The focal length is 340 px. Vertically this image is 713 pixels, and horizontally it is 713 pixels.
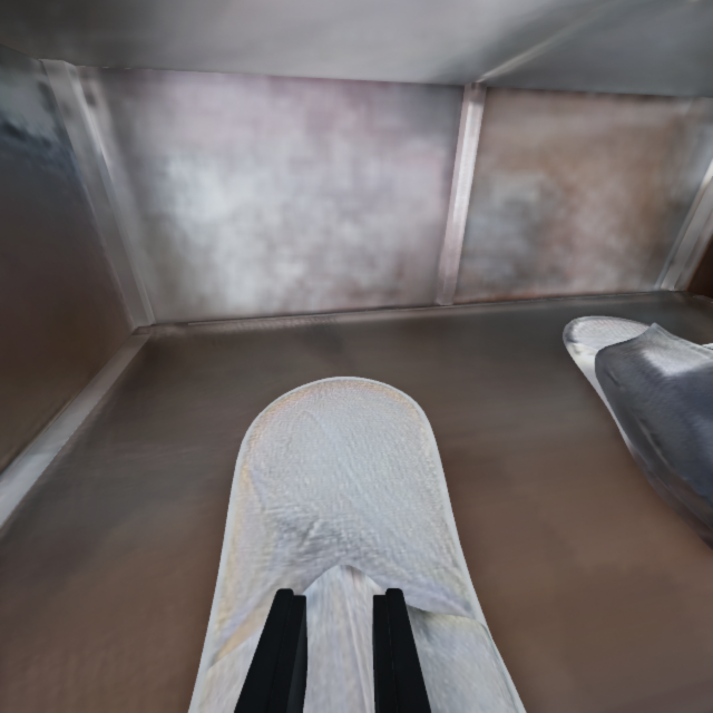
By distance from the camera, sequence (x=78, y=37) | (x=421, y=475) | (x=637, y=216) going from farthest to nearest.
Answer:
1. (x=637, y=216)
2. (x=78, y=37)
3. (x=421, y=475)

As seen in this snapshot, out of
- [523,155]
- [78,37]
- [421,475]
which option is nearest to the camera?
[421,475]

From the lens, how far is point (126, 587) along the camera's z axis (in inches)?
5.76

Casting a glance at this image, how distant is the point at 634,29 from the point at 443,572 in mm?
315

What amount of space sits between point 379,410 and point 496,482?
0.269 ft

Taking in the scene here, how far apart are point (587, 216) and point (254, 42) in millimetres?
424

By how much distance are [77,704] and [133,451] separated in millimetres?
125

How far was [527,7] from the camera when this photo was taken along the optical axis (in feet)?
0.564

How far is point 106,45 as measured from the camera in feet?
0.763

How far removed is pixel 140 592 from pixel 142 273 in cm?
32.9

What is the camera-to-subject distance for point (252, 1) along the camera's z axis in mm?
168

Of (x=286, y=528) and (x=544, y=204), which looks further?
(x=544, y=204)

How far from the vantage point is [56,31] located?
20.9 centimetres

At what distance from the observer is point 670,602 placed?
143 mm

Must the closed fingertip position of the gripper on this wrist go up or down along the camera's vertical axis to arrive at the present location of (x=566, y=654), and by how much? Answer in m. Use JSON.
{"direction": "down", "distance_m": 0.045}

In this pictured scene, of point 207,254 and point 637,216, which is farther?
point 637,216

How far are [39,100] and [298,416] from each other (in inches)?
12.36

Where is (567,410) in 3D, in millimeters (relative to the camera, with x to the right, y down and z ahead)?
(159, 41, 254)

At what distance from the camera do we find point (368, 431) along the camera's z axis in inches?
8.25

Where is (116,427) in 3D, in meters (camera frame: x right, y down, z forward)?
(-0.168, 0.049, 0.235)

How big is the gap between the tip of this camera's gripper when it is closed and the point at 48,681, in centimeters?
12.2

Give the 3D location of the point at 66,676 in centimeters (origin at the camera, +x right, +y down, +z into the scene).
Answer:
(-10.4, 11.5, 12.1)

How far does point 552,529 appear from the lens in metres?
0.171

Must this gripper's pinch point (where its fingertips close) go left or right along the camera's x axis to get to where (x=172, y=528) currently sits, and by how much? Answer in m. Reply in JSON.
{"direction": "left", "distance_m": 0.089}

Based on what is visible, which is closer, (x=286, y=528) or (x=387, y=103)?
(x=286, y=528)

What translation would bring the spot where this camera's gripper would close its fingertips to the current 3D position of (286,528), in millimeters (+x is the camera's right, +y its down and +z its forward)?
(-28, 11, 71)

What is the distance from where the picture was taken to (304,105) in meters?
0.324
